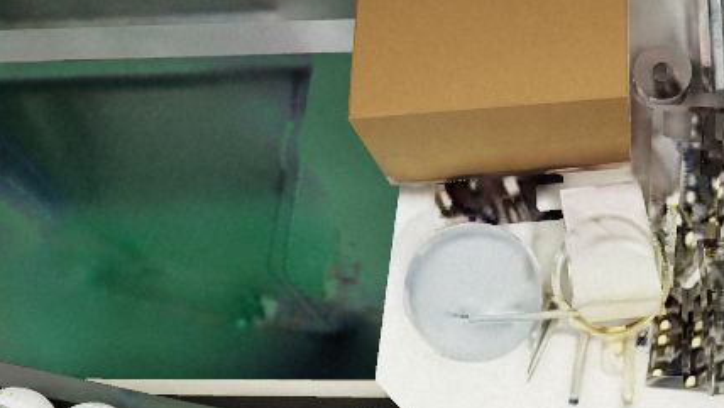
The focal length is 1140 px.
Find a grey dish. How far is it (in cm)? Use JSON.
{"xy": [501, 261], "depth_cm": 86.1}
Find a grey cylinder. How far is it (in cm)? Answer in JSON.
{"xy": [660, 63], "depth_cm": 86.1}
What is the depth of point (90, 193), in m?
1.013
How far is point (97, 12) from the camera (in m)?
1.050
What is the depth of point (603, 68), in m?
0.736
